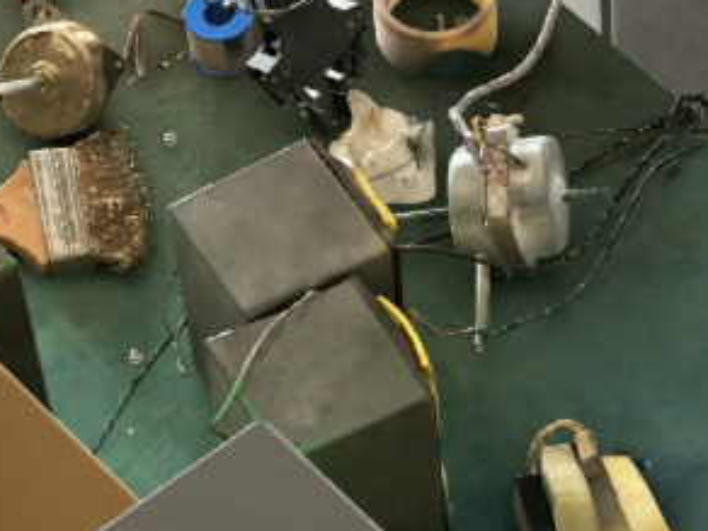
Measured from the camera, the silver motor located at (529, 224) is 3.0 m away.
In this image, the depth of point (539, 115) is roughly 3.2 m.
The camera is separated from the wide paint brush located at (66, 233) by 3.1 m.
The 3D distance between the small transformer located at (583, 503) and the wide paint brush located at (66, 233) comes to 0.4 m.
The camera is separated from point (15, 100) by 3.2 m.
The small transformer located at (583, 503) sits 2.9 m from the camera.
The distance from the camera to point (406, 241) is 3.1 m.
